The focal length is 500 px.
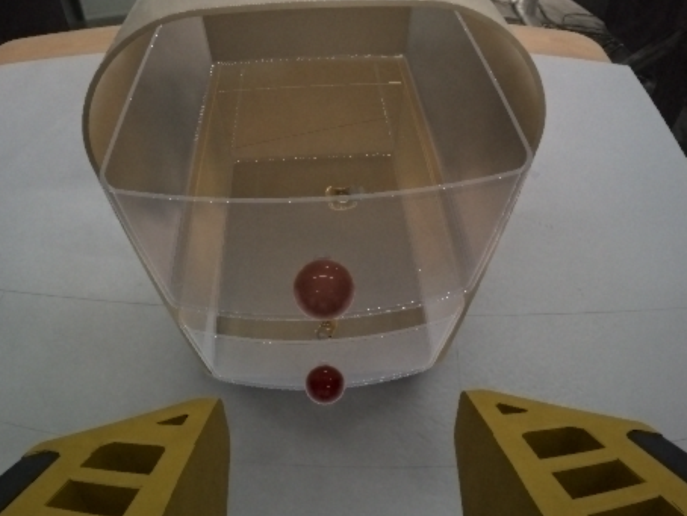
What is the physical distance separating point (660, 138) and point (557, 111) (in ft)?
0.355

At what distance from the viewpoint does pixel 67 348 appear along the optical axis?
0.898 ft

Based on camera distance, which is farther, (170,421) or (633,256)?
(633,256)

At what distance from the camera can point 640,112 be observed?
42.0cm

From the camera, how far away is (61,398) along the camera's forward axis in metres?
0.255

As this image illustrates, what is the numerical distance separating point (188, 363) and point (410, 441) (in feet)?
0.427

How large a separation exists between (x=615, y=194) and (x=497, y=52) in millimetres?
266

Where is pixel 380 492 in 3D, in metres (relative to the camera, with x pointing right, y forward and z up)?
(0.019, 0.235, -0.118)

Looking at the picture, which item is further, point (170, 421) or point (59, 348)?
point (59, 348)

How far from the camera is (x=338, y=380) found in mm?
208

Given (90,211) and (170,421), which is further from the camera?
(90,211)

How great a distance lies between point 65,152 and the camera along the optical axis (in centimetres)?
37.4

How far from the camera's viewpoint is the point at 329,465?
0.797ft

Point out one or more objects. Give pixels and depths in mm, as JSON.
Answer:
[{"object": "cream container", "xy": [283, 106], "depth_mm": 241}]

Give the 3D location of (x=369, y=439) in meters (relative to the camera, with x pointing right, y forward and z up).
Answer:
(0.014, 0.251, -0.095)

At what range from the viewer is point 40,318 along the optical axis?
0.933 feet

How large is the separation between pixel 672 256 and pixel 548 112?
17.0 centimetres

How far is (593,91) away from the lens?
43.5 cm
